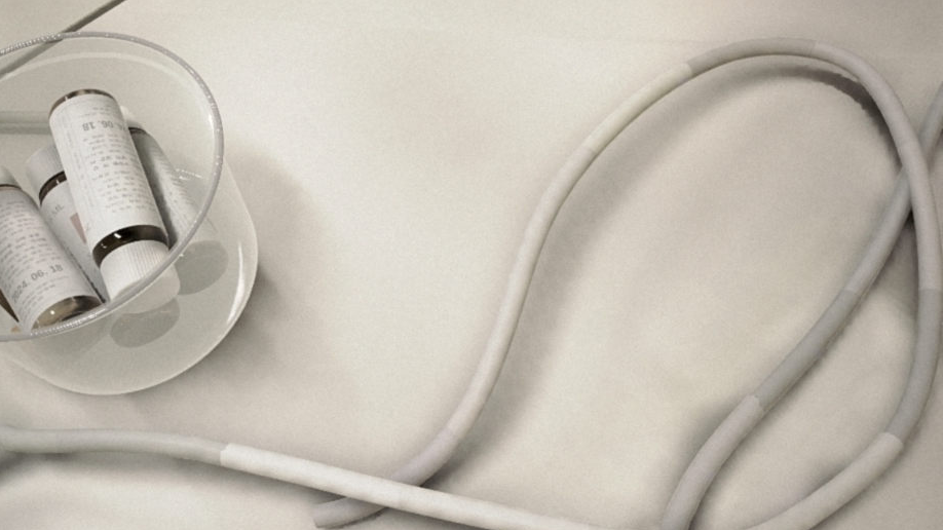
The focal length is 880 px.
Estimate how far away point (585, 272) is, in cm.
32.2
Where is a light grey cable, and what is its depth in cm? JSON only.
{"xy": [789, 370], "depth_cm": 28.4}
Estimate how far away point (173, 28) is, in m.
0.40
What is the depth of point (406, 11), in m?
0.40
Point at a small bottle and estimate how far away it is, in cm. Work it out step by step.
Position in the image: (85, 126)
Endpoints: (74, 201), (144, 175)
Size in the image = sqrt((144 - 74)^2 + (201 - 175)^2) = 75 px
Physical size: about 2.3 cm
Depth = focal length * physical size / size in the image = 880 * 2.3 / 75 = 27.0 cm
